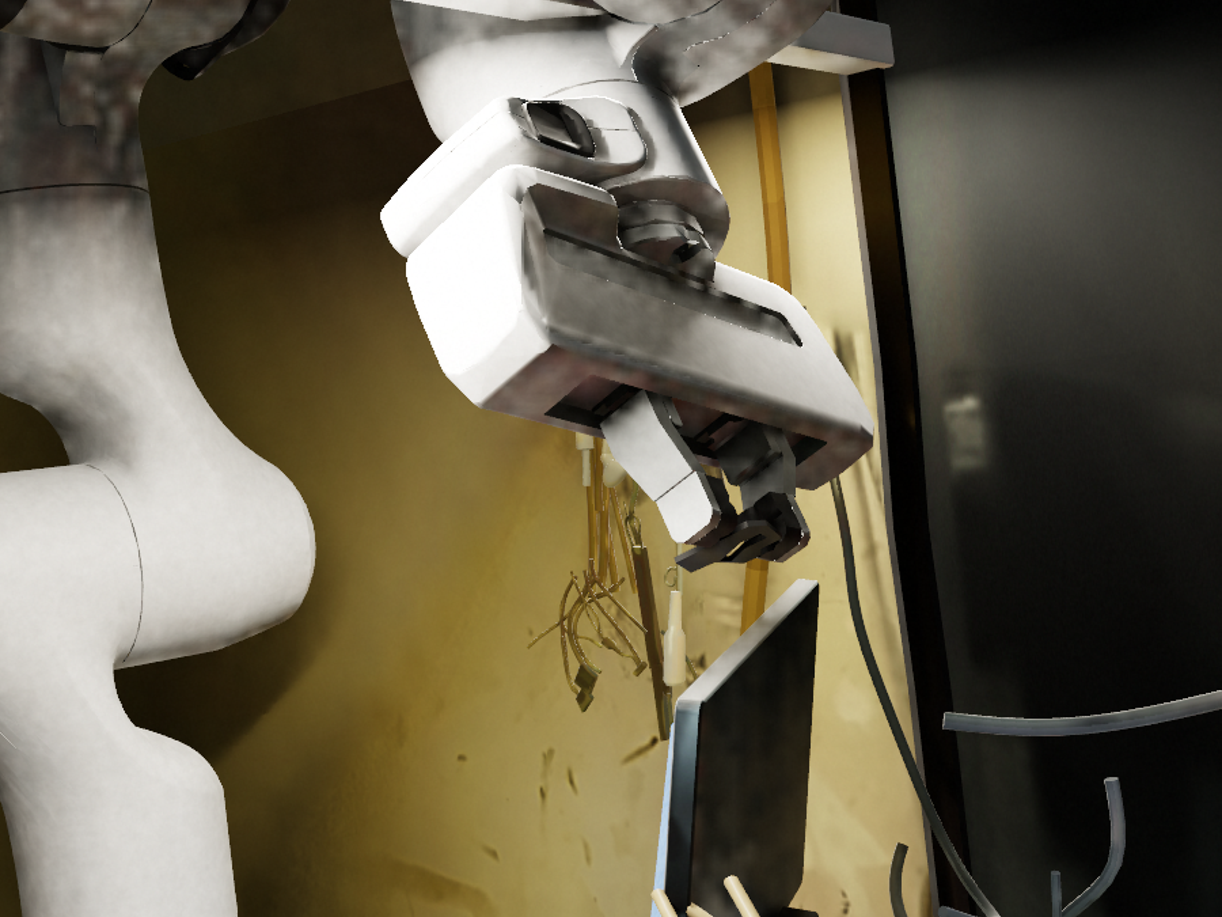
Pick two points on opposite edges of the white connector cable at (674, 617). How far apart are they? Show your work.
Real size ≈ 5.9 cm
Edge pixels: (674, 566), (674, 685)
Size in pixels = 685 - 566 = 119 px
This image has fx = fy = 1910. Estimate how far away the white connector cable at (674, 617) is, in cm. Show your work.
Depth = focal length × real size / size in pixels = 1910 × 5.9 / 119 = 94.7 cm
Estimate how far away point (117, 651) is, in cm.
97.5
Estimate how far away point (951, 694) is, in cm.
88.4
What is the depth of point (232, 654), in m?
1.194
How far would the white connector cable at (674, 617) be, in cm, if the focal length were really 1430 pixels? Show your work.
Depth = focal length × real size / size in pixels = 1430 × 5.9 / 119 = 70.9 cm
